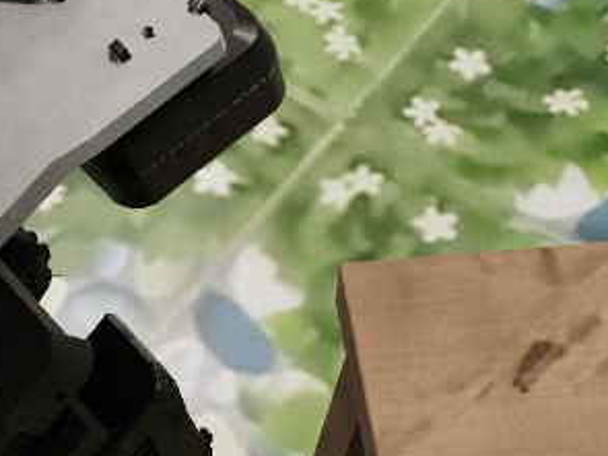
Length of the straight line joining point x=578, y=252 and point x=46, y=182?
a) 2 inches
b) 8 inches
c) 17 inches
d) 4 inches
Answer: c
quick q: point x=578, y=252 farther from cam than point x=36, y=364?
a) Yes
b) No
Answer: a
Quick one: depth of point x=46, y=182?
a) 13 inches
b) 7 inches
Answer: a
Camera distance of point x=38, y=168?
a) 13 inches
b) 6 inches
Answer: a
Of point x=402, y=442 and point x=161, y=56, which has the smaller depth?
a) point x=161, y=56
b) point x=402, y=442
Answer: a
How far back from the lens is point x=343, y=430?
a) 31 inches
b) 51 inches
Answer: a
